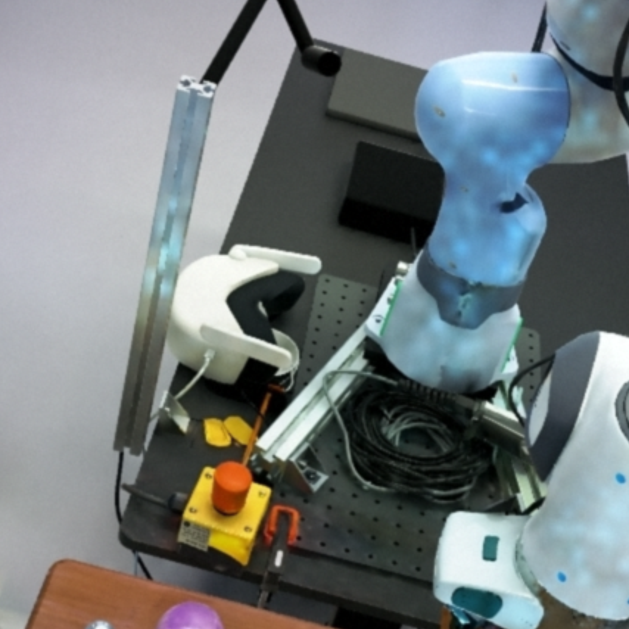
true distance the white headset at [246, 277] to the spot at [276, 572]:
0.40 meters
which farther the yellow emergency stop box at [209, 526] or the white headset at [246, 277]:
The white headset
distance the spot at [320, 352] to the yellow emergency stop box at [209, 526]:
0.35 meters
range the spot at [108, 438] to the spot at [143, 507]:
1.03 meters
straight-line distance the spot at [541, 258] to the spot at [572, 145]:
0.57 meters
